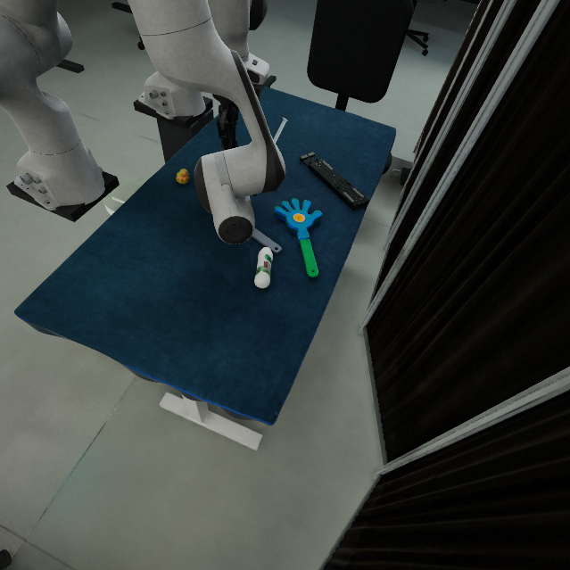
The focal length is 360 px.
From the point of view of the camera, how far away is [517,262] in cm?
69.1

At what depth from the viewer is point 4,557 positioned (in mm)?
1038

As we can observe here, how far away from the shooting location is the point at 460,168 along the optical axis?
906 millimetres

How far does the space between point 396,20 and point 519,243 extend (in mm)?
1378

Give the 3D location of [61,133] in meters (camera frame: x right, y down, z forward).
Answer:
(-0.488, -0.330, 0.777)

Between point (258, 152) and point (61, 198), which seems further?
point (61, 198)

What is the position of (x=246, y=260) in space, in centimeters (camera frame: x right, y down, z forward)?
(-9.6, -6.2, 88.8)

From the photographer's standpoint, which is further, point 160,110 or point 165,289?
point 160,110

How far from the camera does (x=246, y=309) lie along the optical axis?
0.81 m

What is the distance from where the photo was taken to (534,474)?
18.33 inches

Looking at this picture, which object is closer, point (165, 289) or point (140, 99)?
point (165, 289)

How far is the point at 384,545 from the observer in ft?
2.48

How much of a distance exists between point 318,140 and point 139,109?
61.5 centimetres

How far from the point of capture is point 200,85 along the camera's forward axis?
0.56 metres

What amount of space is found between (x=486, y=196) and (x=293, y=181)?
1.722 feet

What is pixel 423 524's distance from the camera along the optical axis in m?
0.66

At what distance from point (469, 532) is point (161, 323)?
0.65 m
